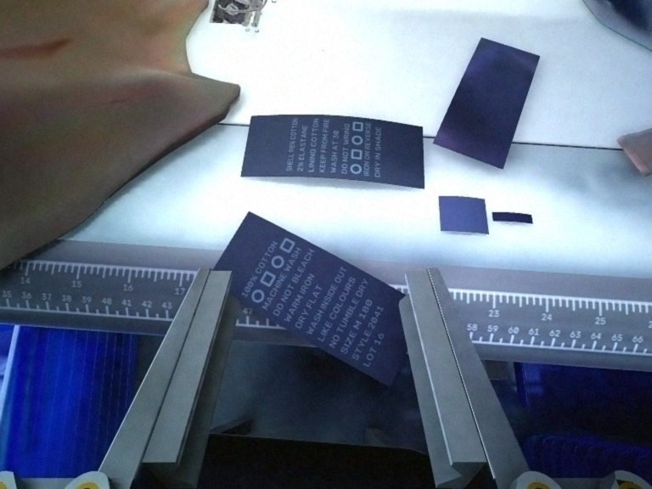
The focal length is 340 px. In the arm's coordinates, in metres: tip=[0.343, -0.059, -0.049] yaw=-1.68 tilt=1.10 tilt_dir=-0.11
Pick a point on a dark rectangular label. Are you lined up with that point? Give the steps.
Dark rectangular label: pixel (283, 283)
Spot straight below the gripper: (319, 290)
Error right in the picture ≈ -0.016 m
Error up in the picture ≈ 0.003 m
Picture right, in the arm's axes = (cos(yaw), sin(yaw)) = (cos(-1.68), sin(-1.68)) = (-0.109, -0.994)
Picture up, in the arm's axes = (-sin(yaw), cos(yaw)) = (0.994, -0.109)
Move = error right × picture right + error up × picture up = -0.016 × (-0.109, -0.994) + 0.003 × (0.994, -0.109) = (0.005, 0.016) m
Target = tip + move = (0.343, -0.059) + (0.005, 0.016) = (0.348, -0.043) m
Length of the move = √(0.005² + 0.016²) = 0.017 m
Lined up (within 0.02 m)? 0.017 < 0.02, so yes
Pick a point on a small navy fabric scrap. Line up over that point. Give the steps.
Small navy fabric scrap: pixel (468, 220)
Spot straight below the gripper: (319, 290)
Error right in the picture ≈ 0.075 m
Error up in the picture ≈ 0.037 m
Picture right, in the arm's axes = (cos(yaw), sin(yaw)) = (cos(-1.68), sin(-1.68)) = (-0.109, -0.994)
Picture up, in the arm's axes = (-sin(yaw), cos(yaw)) = (0.994, -0.109)
Move = error right × picture right + error up × picture up = 0.075 × (-0.109, -0.994) + 0.037 × (0.994, -0.109) = (0.029, -0.079) m
Target = tip + move = (0.343, -0.059) + (0.029, -0.079) = (0.372, -0.138) m
Length of the move = √(0.029² + (-0.079)²) = 0.084 m
Already lined up (within 0.02 m)? 0.084 ≥ 0.02, so no
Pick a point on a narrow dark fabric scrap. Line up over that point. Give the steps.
Narrow dark fabric scrap: pixel (498, 215)
Spot straight below the gripper: (319, 290)
Error right in the picture ≈ 0.091 m
Error up in the picture ≈ 0.040 m
Picture right, in the arm's axes = (cos(yaw), sin(yaw)) = (cos(-1.68), sin(-1.68)) = (-0.109, -0.994)
Picture up, in the arm's axes = (-sin(yaw), cos(yaw)) = (0.994, -0.109)
Move = error right × picture right + error up × picture up = 0.091 × (-0.109, -0.994) + 0.040 × (0.994, -0.109) = (0.030, -0.095) m
Target = tip + move = (0.343, -0.059) + (0.030, -0.095) = (0.373, -0.154) m
Length of the move = √(0.030² + (-0.095)²) = 0.100 m
Already lined up (within 0.02 m)? 0.100 ≥ 0.02, so no
